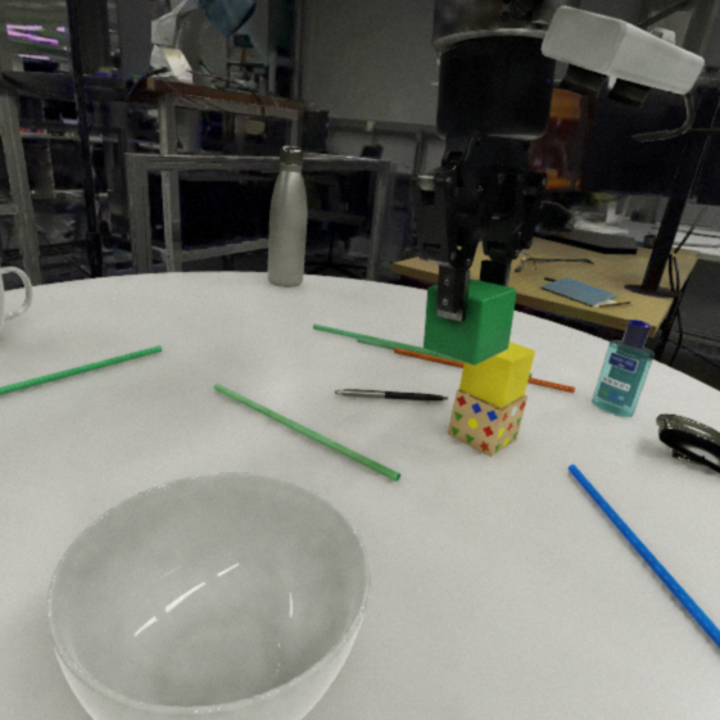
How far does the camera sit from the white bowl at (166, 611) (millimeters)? 310
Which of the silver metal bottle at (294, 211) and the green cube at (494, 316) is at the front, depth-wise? green cube
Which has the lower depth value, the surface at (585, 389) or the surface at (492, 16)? surface at (492, 16)
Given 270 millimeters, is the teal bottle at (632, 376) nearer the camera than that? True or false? false
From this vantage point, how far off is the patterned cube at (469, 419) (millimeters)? 539
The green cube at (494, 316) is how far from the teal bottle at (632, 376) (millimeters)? 327
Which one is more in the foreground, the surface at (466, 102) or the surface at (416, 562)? surface at (466, 102)
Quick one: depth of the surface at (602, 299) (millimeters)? 1155
